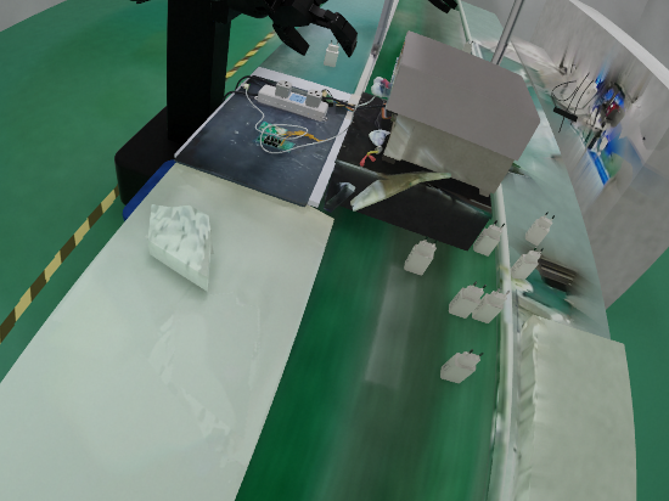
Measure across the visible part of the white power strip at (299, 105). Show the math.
Actual size ≈ 18.0 cm
Edges: (258, 93), (325, 113)
Size in the image = sqrt((325 - 258)^2 + (113 - 93)^2) = 70 px
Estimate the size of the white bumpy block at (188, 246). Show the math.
Actual size ≈ 10.9 cm
Edges: (147, 240), (212, 250)
Size in the image = sqrt((212 - 147)^2 + (250 - 240)^2) = 66 px
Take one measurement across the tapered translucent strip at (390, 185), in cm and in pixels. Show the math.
Actual size ≈ 16.8 cm
Edges: (350, 200), (431, 171)
Size in the image = sqrt((431 - 350)^2 + (200 - 171)^2) = 86 px
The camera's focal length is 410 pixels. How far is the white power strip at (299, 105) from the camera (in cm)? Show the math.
Depth = focal length * actual size / size in the image = 410 * 18.0 / 70 = 105.4 cm
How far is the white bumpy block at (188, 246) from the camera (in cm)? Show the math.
Depth = focal length * actual size / size in the image = 410 * 10.9 / 66 = 67.7 cm
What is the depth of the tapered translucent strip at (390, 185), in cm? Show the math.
Depth = focal length * actual size / size in the image = 410 * 16.8 / 86 = 80.1 cm
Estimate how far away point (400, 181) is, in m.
0.743
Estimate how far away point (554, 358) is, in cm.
56.8
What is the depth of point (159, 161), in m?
1.493
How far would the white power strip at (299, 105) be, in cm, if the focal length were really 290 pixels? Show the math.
Depth = focal length * actual size / size in the image = 290 * 18.0 / 70 = 74.6 cm
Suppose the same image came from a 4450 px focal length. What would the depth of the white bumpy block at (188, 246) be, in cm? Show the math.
Depth = focal length * actual size / size in the image = 4450 * 10.9 / 66 = 734.9 cm
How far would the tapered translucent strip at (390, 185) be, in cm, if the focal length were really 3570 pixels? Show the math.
Depth = focal length * actual size / size in the image = 3570 * 16.8 / 86 = 697.4 cm
